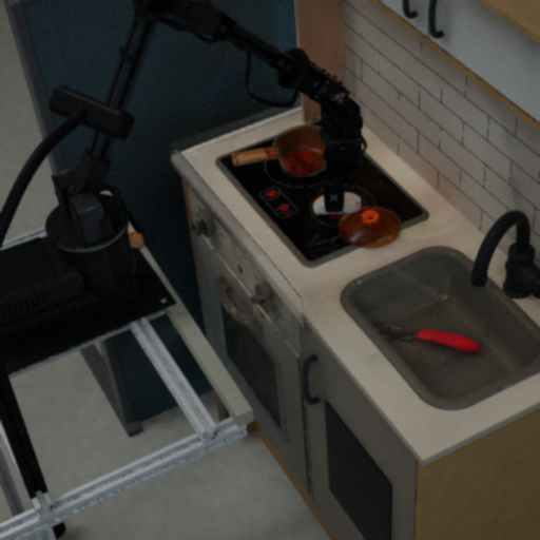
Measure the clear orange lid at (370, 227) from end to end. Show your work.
Physical size ≈ 8.4 cm
Opposite edges: (338, 227), (401, 227)
Size in pixels = 401 - 338 = 63 px
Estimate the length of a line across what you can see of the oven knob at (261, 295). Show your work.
Physical size ≈ 4.2 cm
Opposite edges: (256, 284), (269, 312)
Size in pixels = √((269 - 256)² + (312 - 284)²) = 31 px
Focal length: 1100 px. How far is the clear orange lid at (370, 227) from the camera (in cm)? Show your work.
Distance from the camera = focal length · physical size / size in pixels = 1100 · 8.4 / 63 = 146.7 cm
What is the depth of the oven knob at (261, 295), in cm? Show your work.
Distance from the camera = focal length · physical size / size in pixels = 1100 · 4.2 / 31 = 149.0 cm
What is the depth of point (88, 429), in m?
2.093
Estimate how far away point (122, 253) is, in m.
1.331
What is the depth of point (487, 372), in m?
1.367
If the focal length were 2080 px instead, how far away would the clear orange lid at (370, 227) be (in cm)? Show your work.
Distance from the camera = focal length · physical size / size in pixels = 2080 · 8.4 / 63 = 277.3 cm
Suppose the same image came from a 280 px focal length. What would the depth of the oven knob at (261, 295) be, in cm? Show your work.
Distance from the camera = focal length · physical size / size in pixels = 280 · 4.2 / 31 = 37.9 cm
